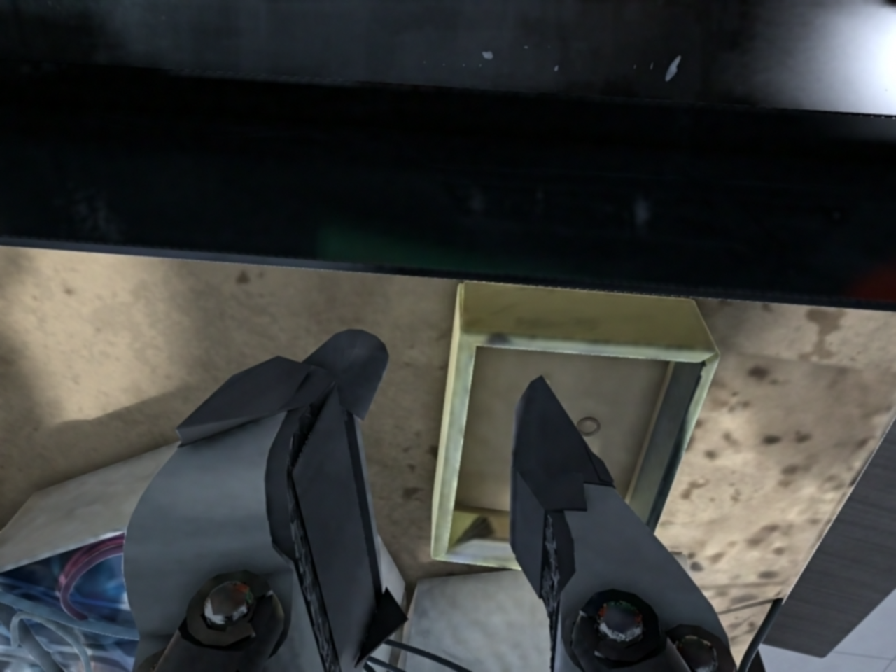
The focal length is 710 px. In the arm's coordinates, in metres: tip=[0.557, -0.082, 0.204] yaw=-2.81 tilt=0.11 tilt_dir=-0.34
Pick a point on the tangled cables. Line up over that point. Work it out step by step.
Tangled cables: pixel (16, 656)
Spot straight below the gripper: (471, 184)
Gap right in the picture: about -0.202 m
Gap up in the picture: about -0.191 m
Picture right, in the arm's axes = (cos(yaw), sin(yaw)) = (cos(-2.81), sin(-2.81)) = (-0.946, -0.326)
Picture up, in the arm's axes = (-sin(yaw), cos(yaw)) = (0.326, -0.946)
Move = gap right * picture right + gap up * picture up = -0.202 * (-0.946, -0.326) + (-0.191) * (0.326, -0.946) = (0.129, 0.247) m
Target = tip + move = (0.557, -0.082) + (0.129, 0.247) = (0.686, 0.165) m
Distance to move = sqrt(0.129^2 + 0.247^2) = 0.279 m
Already lined up (within 0.02 m)? 0.279 >= 0.02, so no
